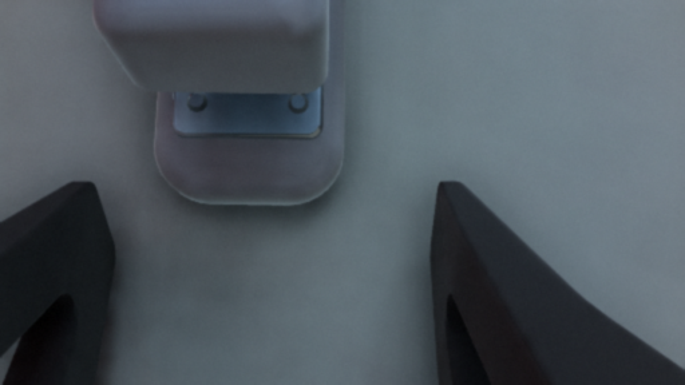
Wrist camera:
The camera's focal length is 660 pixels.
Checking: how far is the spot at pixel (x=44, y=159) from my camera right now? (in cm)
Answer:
9.8 cm.
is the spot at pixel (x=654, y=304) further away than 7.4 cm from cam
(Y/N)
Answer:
Y.
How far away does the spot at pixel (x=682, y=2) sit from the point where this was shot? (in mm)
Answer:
105 mm.
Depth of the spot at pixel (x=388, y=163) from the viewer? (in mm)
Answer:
99 mm.
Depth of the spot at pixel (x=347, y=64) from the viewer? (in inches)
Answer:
4.0 in.
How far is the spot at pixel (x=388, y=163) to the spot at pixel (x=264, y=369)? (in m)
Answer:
0.035 m.
